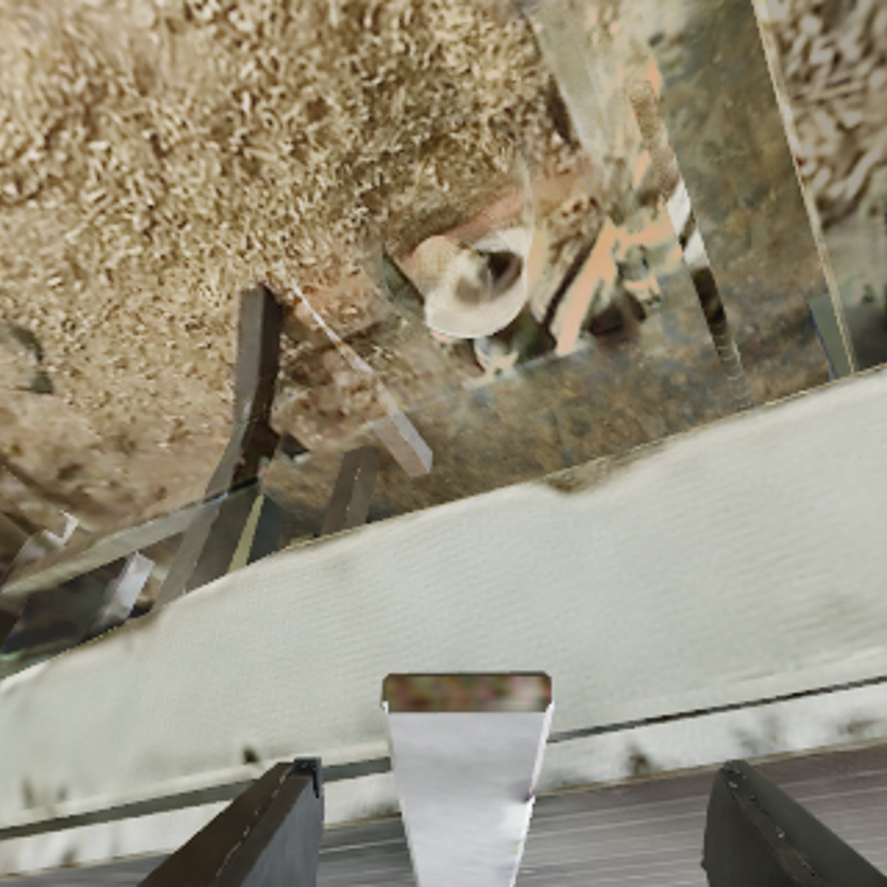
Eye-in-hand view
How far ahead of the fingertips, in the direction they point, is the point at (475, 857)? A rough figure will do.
Roughly 3cm
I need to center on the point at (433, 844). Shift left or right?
Left
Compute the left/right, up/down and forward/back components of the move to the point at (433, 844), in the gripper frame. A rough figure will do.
Left: 1cm, down: 4cm, forward: 3cm
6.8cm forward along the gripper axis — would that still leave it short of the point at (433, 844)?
No
